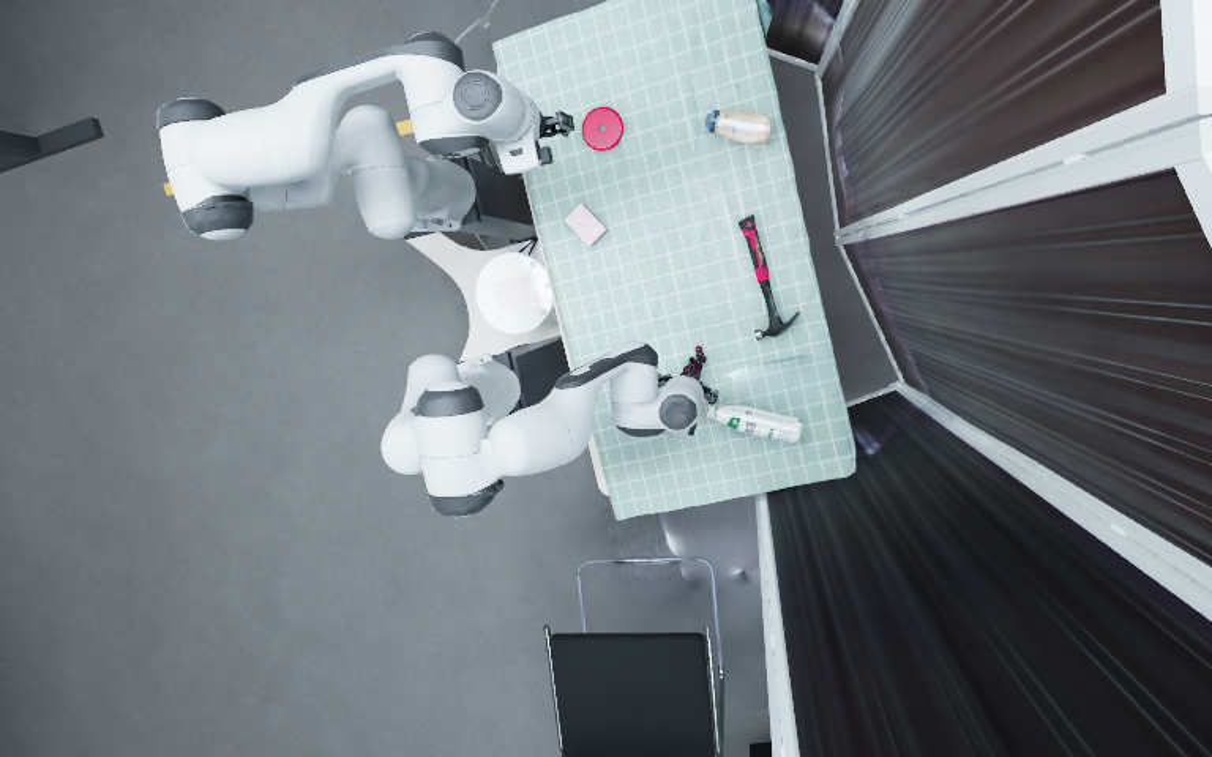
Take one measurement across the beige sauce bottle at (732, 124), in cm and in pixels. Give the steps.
Actual size ≈ 15.0 cm
Endpoints: (704, 118), (771, 132)
Size in the image = sqrt((771 - 704)^2 + (132 - 118)^2) = 68 px
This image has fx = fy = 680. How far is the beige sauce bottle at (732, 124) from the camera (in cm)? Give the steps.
Depth = focal length * actual size / size in the image = 680 * 15.0 / 68 = 150.0 cm
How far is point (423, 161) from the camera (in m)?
1.45
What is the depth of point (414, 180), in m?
1.39
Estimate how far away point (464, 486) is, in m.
1.05
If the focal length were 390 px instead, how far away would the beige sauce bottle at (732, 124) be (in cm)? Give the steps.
Depth = focal length * actual size / size in the image = 390 * 15.0 / 68 = 86.0 cm
